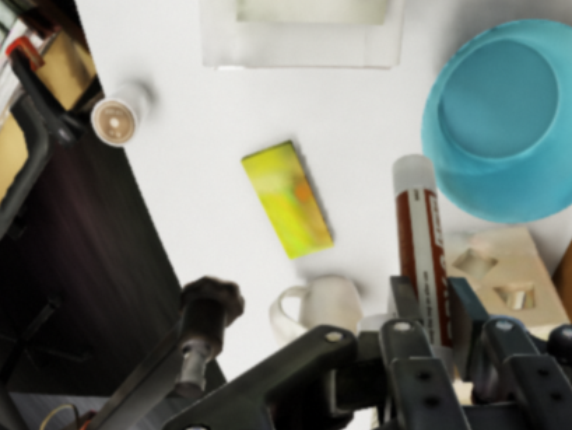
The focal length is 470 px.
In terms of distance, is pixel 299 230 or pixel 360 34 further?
pixel 299 230

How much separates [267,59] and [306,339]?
0.184 m

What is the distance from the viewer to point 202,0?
0.242m

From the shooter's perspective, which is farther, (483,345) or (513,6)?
(513,6)

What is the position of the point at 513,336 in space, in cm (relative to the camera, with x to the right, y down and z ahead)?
(6.0, 3.2, 11.1)

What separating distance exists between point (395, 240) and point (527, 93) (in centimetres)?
20.5

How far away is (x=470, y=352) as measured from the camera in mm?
127

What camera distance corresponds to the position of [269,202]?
461 millimetres

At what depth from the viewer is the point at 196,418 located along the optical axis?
0.086m

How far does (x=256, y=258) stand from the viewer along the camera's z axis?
520 millimetres

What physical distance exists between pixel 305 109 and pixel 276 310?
0.195m

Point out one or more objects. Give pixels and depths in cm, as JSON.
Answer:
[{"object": "yellow block", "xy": [265, 174], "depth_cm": 44.3}, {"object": "blue bowl", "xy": [540, 91], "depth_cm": 37.6}, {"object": "small white cup", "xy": [116, 130], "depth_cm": 39.4}]

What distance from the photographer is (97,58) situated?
1.322 feet

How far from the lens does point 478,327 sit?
125mm

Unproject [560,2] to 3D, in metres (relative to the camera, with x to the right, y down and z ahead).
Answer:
(0.229, -0.189, 0.329)

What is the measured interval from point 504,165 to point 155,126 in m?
0.336

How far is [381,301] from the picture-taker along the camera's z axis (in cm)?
54.1

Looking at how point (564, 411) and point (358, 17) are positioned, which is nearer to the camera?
point (564, 411)
